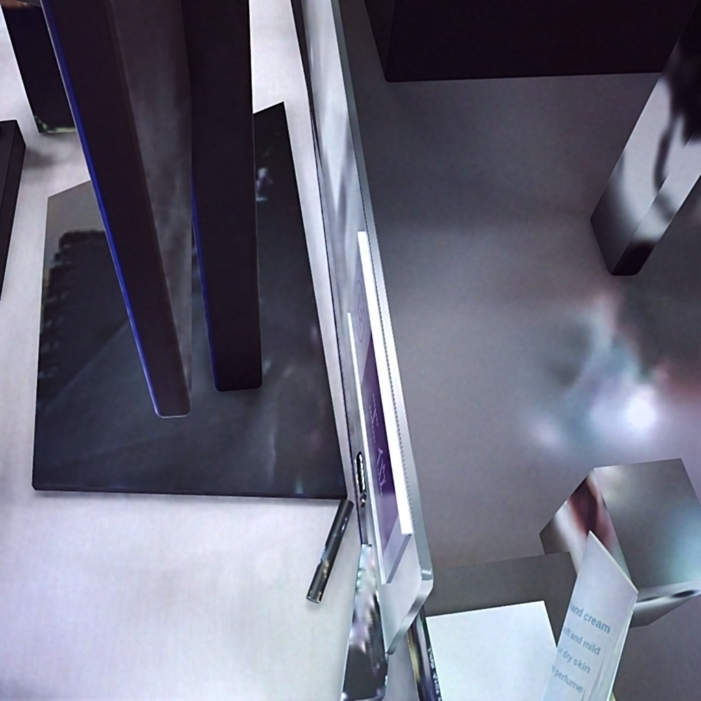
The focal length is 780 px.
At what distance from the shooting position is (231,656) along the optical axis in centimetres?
48.4

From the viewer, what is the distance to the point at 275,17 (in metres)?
0.835

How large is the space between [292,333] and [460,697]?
294mm

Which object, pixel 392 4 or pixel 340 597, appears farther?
pixel 392 4

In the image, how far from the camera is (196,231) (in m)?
0.426

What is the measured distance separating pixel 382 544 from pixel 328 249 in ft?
0.984

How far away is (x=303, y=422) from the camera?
1.854 ft

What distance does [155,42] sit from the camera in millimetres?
206

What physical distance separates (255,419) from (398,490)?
0.207 metres

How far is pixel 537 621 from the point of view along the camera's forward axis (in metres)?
0.442

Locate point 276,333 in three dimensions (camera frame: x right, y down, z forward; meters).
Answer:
(-0.057, -0.014, 0.605)

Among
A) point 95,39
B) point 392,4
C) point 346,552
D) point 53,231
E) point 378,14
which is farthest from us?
point 378,14

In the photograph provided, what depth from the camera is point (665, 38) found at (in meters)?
0.793

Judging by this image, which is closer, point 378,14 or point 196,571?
point 196,571

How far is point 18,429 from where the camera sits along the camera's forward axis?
0.555 meters

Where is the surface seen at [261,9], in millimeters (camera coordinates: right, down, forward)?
(-97, -369, 841)

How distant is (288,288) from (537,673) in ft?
1.119
